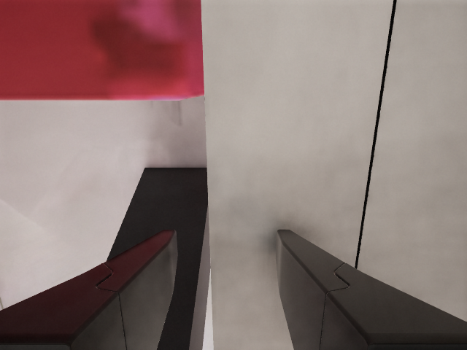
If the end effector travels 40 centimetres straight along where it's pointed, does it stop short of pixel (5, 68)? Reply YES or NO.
NO
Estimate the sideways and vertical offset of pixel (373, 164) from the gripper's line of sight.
right by 4.4 centimetres; up by 2.3 centimetres
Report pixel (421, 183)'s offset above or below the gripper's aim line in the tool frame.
up by 1.7 centimetres
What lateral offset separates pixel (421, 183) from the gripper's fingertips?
right by 5.9 centimetres
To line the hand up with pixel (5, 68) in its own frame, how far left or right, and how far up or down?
left by 20.9 centimetres; down by 2.6 centimetres
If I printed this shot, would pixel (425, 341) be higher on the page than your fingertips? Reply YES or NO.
NO
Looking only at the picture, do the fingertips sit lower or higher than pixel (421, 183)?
lower
